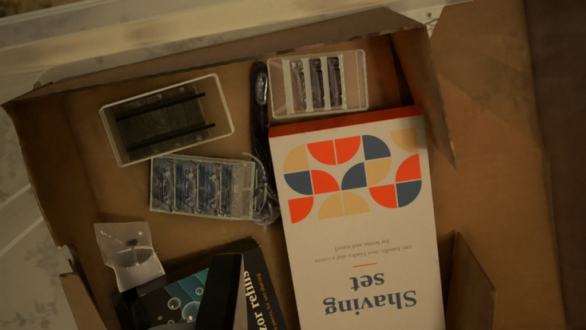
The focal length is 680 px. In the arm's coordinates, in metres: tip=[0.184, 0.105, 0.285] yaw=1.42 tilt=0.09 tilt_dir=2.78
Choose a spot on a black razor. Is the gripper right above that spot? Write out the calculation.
Black razor: pixel (260, 87)
Where the gripper would land: (319, 101)
Gap right in the image ≈ -0.043 m
Gap up in the image ≈ 0.013 m
Image right, in the arm's axes = (cos(yaw), sin(yaw)) = (cos(1.42), sin(1.42)) = (0.150, 0.989)
Image up, in the arm's axes = (-sin(yaw), cos(yaw)) = (-0.989, 0.150)
Move = gap right × image right + gap up × image up = -0.043 × (0.150, 0.989) + 0.013 × (-0.989, 0.150) = (-0.019, -0.041) m
Goal = tip + move = (0.184, 0.105) + (-0.019, -0.041) = (0.165, 0.064) m
Length of the move = √((-0.019)² + (-0.041)²) = 0.045 m
Lined up (within 0.02 m)? 0.045 ≥ 0.02, so no
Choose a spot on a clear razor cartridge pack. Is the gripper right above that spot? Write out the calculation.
Clear razor cartridge pack: pixel (174, 174)
Where the gripper would land: (319, 101)
Gap right in the image ≈ -0.110 m
Gap up in the image ≈ -0.049 m
Image right, in the arm's axes = (cos(yaw), sin(yaw)) = (cos(1.42), sin(1.42)) = (0.150, 0.989)
Image up, in the arm's axes = (-sin(yaw), cos(yaw)) = (-0.989, 0.150)
Move = gap right × image right + gap up × image up = -0.110 × (0.150, 0.989) + (-0.049) × (-0.989, 0.150) = (0.032, -0.116) m
Goal = tip + move = (0.184, 0.105) + (0.032, -0.116) = (0.216, -0.011) m
Length of the move = √(0.032² + (-0.116)²) = 0.120 m
Lined up (within 0.02 m)? 0.120 ≥ 0.02, so no
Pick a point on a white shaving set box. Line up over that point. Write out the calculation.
White shaving set box: pixel (373, 180)
Where the gripper would land: (319, 101)
Gap right in the image ≈ 0.034 m
Gap up in the image ≈ -0.053 m
Image right, in the arm's axes = (cos(yaw), sin(yaw)) = (cos(1.42), sin(1.42)) = (0.150, 0.989)
Image up, in the arm's axes = (-sin(yaw), cos(yaw)) = (-0.989, 0.150)
Move = gap right × image right + gap up × image up = 0.034 × (0.150, 0.989) + (-0.053) × (-0.989, 0.150) = (0.058, 0.026) m
Goal = tip + move = (0.184, 0.105) + (0.058, 0.026) = (0.242, 0.131) m
Length of the move = √(0.058² + 0.026²) = 0.064 m
Lined up before the move (within 0.02 m)? 0.064 ≥ 0.02, so no
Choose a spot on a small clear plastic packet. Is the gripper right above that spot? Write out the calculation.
Small clear plastic packet: pixel (116, 243)
Where the gripper would land: (319, 101)
Gap right in the image ≈ -0.154 m
Gap up in the image ≈ -0.096 m
Image right, in the arm's axes = (cos(yaw), sin(yaw)) = (cos(1.42), sin(1.42)) = (0.150, 0.989)
Image up, in the arm's axes = (-sin(yaw), cos(yaw)) = (-0.989, 0.150)
Move = gap right × image right + gap up × image up = -0.154 × (0.150, 0.989) + (-0.096) × (-0.989, 0.150) = (0.072, -0.167) m
Goal = tip + move = (0.184, 0.105) + (0.072, -0.167) = (0.256, -0.062) m
Length of the move = √(0.072² + (-0.167)²) = 0.182 m
Lined up (within 0.02 m)? 0.182 ≥ 0.02, so no
